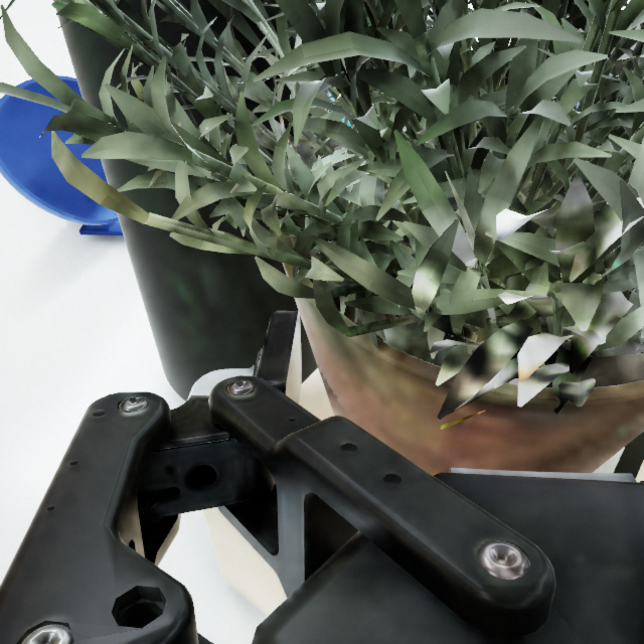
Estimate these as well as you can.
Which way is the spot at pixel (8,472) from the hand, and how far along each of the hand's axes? left 15.9 cm, down 7.9 cm, forward 3.0 cm
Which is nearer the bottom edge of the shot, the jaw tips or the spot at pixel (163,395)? the spot at pixel (163,395)
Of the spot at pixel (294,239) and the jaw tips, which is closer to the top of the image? the spot at pixel (294,239)
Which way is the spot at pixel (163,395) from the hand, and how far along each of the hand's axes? left 10.8 cm, down 6.6 cm, forward 6.5 cm
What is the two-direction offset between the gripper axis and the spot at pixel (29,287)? left 18.8 cm, down 4.3 cm
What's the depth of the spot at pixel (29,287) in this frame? 30.9 cm
